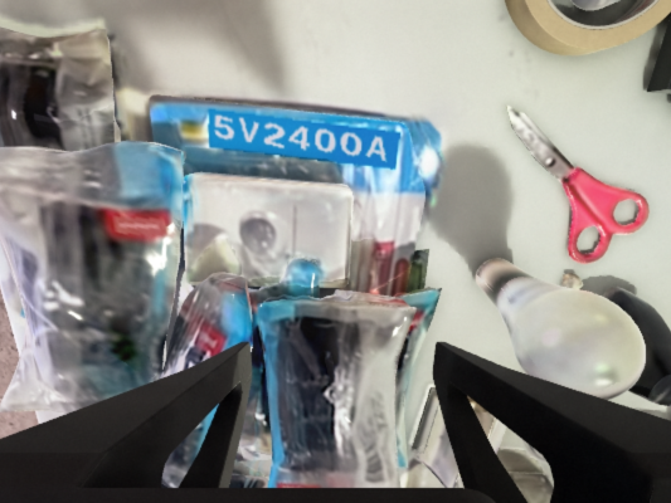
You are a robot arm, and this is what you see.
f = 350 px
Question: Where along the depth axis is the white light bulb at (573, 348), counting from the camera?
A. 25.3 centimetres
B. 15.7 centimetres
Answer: B

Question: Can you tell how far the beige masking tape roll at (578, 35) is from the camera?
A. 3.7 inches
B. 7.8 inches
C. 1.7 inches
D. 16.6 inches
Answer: B

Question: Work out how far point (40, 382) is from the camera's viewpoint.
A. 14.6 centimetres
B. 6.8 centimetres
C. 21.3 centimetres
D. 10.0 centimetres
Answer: C

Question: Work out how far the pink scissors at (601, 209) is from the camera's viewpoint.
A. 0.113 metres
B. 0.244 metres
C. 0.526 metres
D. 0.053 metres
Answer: B

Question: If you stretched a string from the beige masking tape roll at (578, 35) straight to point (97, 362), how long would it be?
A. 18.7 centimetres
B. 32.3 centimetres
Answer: B

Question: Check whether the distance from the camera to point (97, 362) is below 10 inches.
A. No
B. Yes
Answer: B

